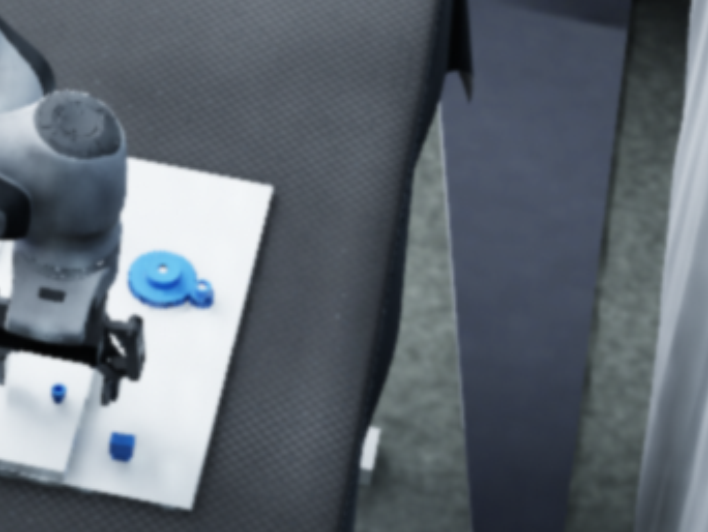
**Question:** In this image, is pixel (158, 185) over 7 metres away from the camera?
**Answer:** no

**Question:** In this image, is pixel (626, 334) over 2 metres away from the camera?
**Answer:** yes

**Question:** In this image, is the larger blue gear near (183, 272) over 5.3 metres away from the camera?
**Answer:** no

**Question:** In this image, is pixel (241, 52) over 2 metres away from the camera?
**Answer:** yes

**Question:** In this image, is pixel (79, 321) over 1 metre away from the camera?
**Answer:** yes

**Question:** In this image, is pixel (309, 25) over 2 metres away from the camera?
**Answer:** yes

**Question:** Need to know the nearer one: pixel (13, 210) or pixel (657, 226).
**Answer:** pixel (13, 210)

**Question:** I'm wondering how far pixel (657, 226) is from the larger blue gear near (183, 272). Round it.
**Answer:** 1.3 metres

